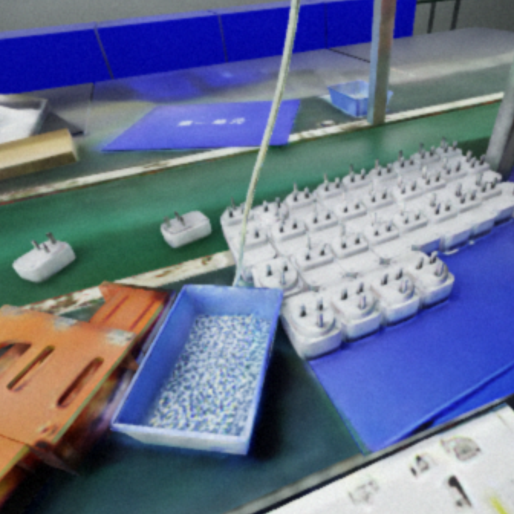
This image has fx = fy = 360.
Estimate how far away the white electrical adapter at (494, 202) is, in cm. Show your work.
True size ≈ 8.7 cm
Edges: (475, 180), (510, 220)
Size in pixels = √((510 - 475)² + (220 - 180)²) = 53 px
Distance from the camera = focal length × true size / size in pixels = 360 × 8.7 / 53 = 59.1 cm
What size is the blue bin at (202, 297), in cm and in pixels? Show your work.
True size ≈ 19.3 cm
Edges: (176, 446), (213, 284)
Size in pixels = √((213 - 176)² + (446 - 284)²) = 166 px
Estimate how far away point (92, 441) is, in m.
0.359
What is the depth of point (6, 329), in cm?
41.2
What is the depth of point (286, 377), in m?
0.417
